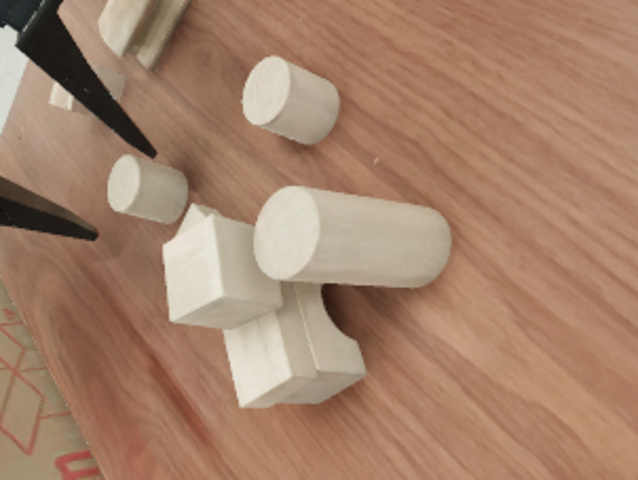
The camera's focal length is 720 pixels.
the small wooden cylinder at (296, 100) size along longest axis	0.04 metres
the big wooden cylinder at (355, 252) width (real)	0.03 metres
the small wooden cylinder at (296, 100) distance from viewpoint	0.29 metres
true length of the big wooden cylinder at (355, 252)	0.07 metres
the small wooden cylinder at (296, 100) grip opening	0.03 metres
